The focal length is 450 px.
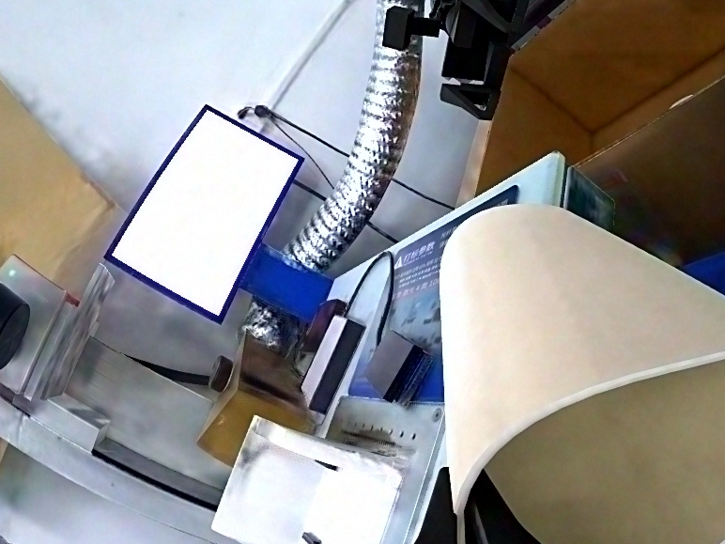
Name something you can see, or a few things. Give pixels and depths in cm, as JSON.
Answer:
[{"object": "white fixture", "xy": [302, 508], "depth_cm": 51.2}, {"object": "long narrow block", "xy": [324, 376], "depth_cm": 68.8}, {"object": "monitor", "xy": [208, 189], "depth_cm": 93.5}]

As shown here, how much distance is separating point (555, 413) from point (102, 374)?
796 millimetres

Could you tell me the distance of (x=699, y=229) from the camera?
503 mm

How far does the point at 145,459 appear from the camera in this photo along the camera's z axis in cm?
72.3

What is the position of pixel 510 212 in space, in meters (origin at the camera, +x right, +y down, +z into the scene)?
(0.069, -0.027, 0.204)

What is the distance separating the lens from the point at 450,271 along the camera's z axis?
0.192 m

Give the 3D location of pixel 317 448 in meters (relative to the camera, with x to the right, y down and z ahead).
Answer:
(-0.043, 0.160, 0.391)

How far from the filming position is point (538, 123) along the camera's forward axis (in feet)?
3.021

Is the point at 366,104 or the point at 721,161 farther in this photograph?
the point at 366,104

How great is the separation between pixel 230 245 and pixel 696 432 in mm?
891

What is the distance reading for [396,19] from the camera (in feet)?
1.348

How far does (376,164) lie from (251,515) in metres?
0.720

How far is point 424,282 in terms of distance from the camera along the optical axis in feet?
1.912

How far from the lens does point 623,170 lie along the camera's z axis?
0.496 meters

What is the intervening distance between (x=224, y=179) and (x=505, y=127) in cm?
61.3

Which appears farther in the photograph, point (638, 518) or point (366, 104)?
point (366, 104)

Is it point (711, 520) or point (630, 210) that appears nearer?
point (711, 520)

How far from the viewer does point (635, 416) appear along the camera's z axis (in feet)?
0.562
